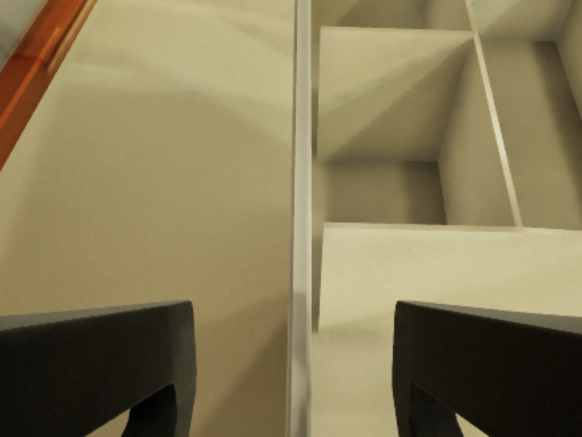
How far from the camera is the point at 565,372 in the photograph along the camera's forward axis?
0.122ft

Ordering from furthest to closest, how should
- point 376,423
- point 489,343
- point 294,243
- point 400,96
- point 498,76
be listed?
point 498,76
point 400,96
point 376,423
point 294,243
point 489,343

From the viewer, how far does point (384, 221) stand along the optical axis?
0.20 meters

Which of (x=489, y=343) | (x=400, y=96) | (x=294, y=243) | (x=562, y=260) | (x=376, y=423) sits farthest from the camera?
(x=400, y=96)

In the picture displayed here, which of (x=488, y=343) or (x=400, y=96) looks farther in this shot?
(x=400, y=96)

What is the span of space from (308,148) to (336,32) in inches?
2.04

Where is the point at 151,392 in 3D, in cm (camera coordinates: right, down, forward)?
(-1.5, 1.9, 6.9)

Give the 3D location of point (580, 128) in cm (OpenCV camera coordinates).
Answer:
(10.1, -3.2, 21.7)

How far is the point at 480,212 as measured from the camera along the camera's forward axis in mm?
159

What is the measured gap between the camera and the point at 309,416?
98mm

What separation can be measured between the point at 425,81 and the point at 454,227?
0.213 ft

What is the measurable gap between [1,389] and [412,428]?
0.05 metres

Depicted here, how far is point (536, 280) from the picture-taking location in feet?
0.48

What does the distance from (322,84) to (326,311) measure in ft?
0.22

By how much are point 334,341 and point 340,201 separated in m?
0.05

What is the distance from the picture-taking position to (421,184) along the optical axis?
204 mm

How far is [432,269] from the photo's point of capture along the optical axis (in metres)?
0.14

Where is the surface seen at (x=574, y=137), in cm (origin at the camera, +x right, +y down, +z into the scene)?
(9.8, -2.8, 21.5)

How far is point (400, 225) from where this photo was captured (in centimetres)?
13.1

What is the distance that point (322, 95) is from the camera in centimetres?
18.6

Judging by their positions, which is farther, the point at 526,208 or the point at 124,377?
the point at 526,208

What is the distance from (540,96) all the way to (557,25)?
0.109ft

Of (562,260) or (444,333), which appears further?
(562,260)
